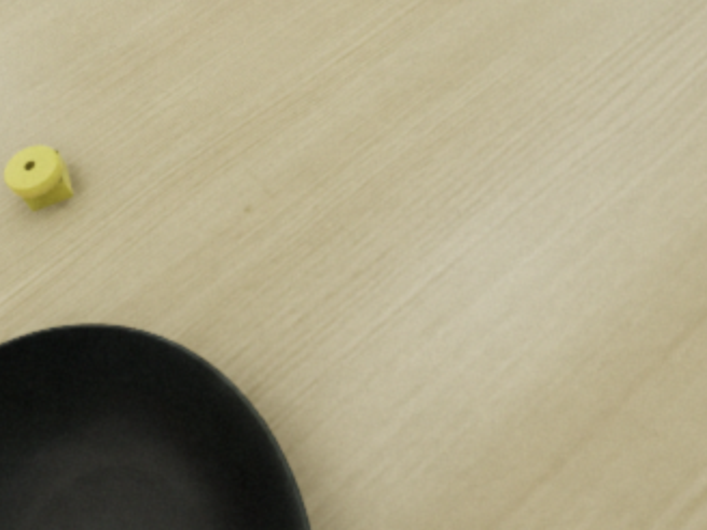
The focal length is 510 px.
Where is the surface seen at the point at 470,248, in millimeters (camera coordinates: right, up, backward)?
(47, 8, -288)

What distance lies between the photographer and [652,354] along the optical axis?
0.27 meters

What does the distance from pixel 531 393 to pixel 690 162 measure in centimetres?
15.4

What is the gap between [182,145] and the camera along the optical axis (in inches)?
12.45

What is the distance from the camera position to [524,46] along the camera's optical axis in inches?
14.51

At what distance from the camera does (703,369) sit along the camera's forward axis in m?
0.26

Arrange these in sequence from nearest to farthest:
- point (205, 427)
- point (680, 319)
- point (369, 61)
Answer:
point (205, 427)
point (680, 319)
point (369, 61)

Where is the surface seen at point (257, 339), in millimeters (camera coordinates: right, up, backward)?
(-53, -37, -252)

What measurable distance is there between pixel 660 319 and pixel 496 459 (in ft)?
0.32

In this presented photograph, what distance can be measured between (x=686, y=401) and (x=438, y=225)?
0.387 feet

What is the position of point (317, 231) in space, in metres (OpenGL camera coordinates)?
(-0.027, 0.018, -0.287)

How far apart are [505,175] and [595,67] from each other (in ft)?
0.33

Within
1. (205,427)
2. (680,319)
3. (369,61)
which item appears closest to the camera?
(205,427)

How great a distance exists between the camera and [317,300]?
0.872ft

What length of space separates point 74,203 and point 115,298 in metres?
0.08

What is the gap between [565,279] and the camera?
28.2 cm

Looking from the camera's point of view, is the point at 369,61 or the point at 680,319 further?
the point at 369,61

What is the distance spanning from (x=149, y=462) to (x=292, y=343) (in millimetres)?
86

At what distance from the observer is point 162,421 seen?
0.698ft

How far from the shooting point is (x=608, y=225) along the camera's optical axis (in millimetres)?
299

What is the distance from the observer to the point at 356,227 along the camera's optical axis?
0.952 ft
